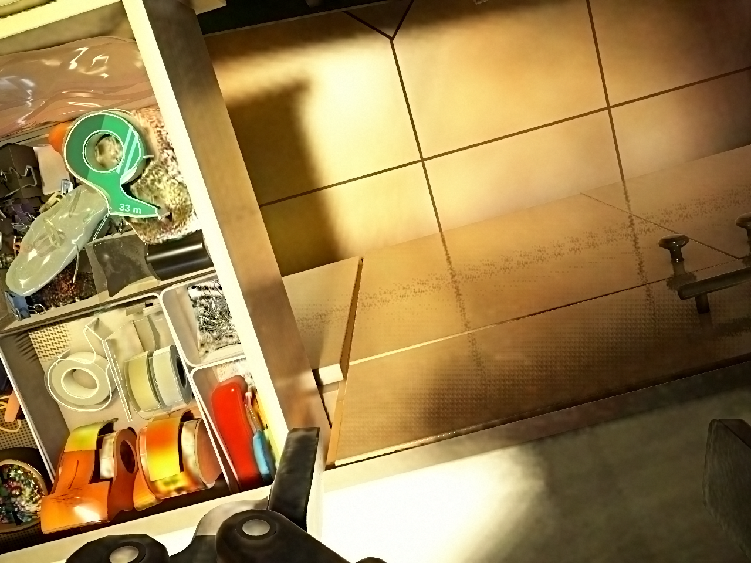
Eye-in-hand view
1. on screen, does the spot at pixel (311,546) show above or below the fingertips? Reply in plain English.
In the photo, the spot at pixel (311,546) is below the fingertips.
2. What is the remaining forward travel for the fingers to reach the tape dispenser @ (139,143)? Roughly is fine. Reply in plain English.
Close to 38 cm.
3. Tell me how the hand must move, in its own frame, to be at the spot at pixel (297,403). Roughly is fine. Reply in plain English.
It's 9 cm to the left, 15 cm down and 39 cm forward in the gripper's frame.
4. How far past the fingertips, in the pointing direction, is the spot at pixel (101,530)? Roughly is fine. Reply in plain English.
30 cm ahead.
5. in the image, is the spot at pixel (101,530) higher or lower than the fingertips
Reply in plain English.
The spot at pixel (101,530) is lower in the image.
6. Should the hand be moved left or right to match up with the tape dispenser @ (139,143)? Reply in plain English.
Should be left.
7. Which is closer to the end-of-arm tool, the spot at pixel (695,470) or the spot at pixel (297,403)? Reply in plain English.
The spot at pixel (695,470) is closer.
